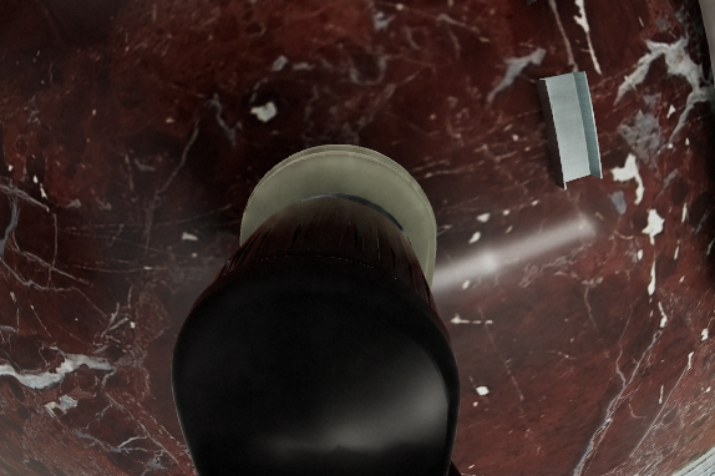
Are the gripper fingertips closer than 6 centimeters to the grey staples at (577, 111)? no
